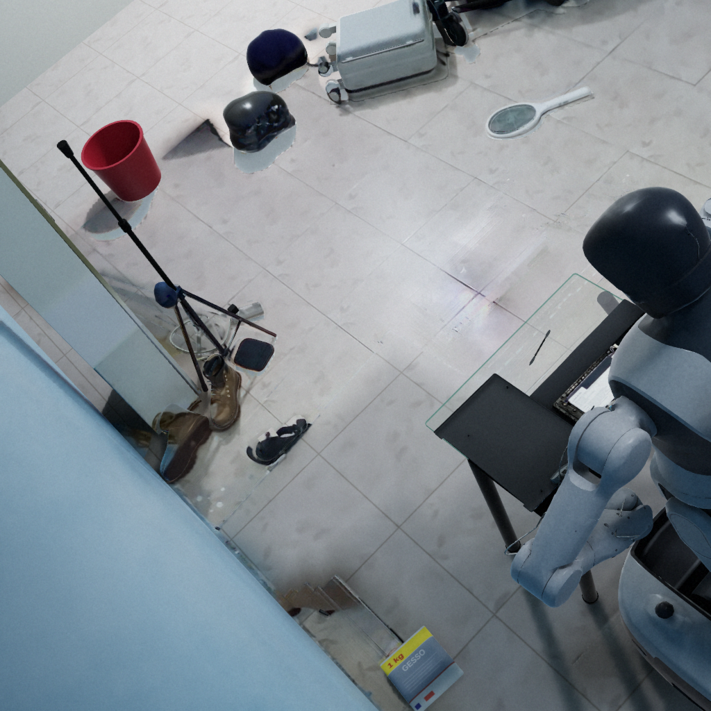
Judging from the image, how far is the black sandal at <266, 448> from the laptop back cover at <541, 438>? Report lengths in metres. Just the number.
1.39

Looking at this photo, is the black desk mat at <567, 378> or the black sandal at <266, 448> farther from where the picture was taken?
black sandal

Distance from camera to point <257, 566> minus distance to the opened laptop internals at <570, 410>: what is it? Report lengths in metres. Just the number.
0.90

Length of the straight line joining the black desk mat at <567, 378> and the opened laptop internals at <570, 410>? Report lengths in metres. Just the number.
0.11

